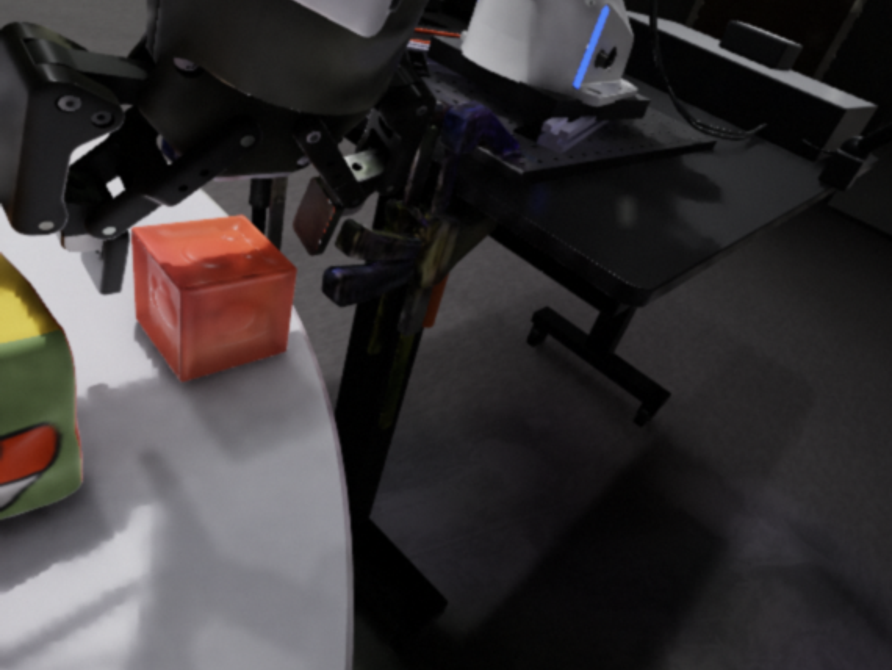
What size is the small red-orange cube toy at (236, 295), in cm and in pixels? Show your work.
Actual span: about 8.0 cm
Edges: (134, 306), (294, 289)
Span in the image = sqrt((294 - 134)^2 + (306 - 289)^2) = 161 px
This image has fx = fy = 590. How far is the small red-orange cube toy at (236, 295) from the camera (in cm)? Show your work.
Distance = focal length * actual span / span in the image = 590 * 8.0 / 161 = 29.3 cm
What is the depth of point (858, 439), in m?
1.760
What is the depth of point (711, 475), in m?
1.448
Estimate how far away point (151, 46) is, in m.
0.172
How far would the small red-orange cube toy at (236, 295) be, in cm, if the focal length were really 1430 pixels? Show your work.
Distance = focal length * actual span / span in the image = 1430 * 8.0 / 161 = 71.1 cm
